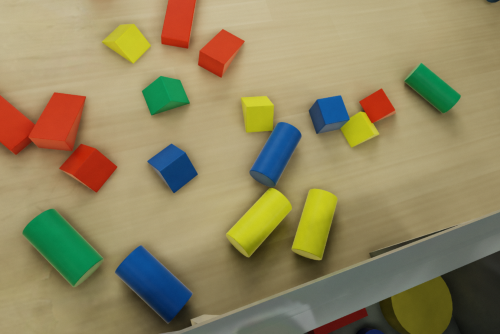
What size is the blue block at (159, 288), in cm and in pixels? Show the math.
Actual size ≈ 6.0 cm
Endpoints: (126, 257), (181, 309)
Size in the image = √((181 - 126)² + (309 - 257)²) = 76 px
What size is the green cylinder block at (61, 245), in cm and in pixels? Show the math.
Actual size ≈ 6.4 cm
Endpoints: (34, 218), (90, 274)
Size in the image = √((90 - 34)² + (274 - 218)²) = 79 px
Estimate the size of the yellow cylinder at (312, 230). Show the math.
Actual size ≈ 6.4 cm
Endpoints: (305, 257), (323, 190)
Size in the image = √((323 - 305)² + (257 - 190)²) = 69 px
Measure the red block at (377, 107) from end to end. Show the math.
Actual size ≈ 3.1 cm
Endpoints: (370, 94), (384, 118)
Size in the image = √((384 - 370)² + (118 - 94)²) = 28 px
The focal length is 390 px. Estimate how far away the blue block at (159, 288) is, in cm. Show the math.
Distance = focal length × actual size / size in the image = 390 × 6.0 / 76 = 30.8 cm
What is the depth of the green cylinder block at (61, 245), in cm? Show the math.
Distance = focal length × actual size / size in the image = 390 × 6.4 / 79 = 31.6 cm
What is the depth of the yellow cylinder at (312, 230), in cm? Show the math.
Distance = focal length × actual size / size in the image = 390 × 6.4 / 69 = 36.2 cm
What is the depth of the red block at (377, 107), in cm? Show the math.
Distance = focal length × actual size / size in the image = 390 × 3.1 / 28 = 43.2 cm
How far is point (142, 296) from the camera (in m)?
0.315
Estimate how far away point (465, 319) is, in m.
0.370
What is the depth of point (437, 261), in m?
0.223
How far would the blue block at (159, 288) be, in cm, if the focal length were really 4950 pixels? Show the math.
Distance = focal length × actual size / size in the image = 4950 × 6.0 / 76 = 390.8 cm
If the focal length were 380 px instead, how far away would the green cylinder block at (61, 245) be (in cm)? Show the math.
Distance = focal length × actual size / size in the image = 380 × 6.4 / 79 = 30.8 cm
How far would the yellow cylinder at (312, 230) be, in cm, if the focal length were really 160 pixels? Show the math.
Distance = focal length × actual size / size in the image = 160 × 6.4 / 69 = 14.8 cm
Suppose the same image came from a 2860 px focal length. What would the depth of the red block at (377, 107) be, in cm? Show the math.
Distance = focal length × actual size / size in the image = 2860 × 3.1 / 28 = 316.6 cm
